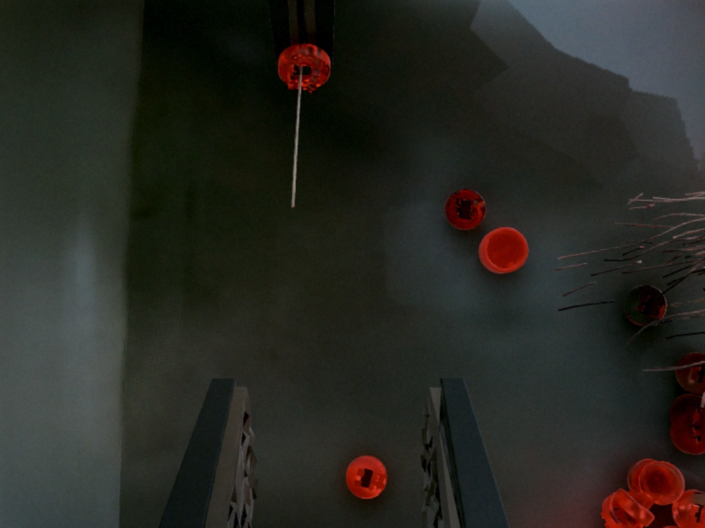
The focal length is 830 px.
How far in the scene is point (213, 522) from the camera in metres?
0.114

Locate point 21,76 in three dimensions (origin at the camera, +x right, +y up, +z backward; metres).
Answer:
(-0.111, 0.063, -0.278)

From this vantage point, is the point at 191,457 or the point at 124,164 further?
the point at 124,164

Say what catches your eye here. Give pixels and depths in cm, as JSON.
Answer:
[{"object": "hollow red cylinder", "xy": [505, 250], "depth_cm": 27.0}, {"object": "short red cylinder", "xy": [477, 205], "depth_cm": 26.7}]

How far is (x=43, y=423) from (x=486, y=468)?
7.66 inches

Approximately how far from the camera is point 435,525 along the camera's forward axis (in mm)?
125

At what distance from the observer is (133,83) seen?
27.8cm

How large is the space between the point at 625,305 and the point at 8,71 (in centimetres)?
21.8

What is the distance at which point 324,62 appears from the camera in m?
0.208

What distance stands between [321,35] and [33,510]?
0.590 ft

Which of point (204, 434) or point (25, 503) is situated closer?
point (204, 434)

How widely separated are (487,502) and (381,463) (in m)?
0.156

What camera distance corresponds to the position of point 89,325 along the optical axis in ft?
0.899

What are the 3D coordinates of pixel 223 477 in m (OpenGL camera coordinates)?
(-0.019, -0.031, -0.122)

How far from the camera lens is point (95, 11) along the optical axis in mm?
279

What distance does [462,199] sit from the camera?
0.270 metres

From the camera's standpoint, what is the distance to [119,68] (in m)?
0.278
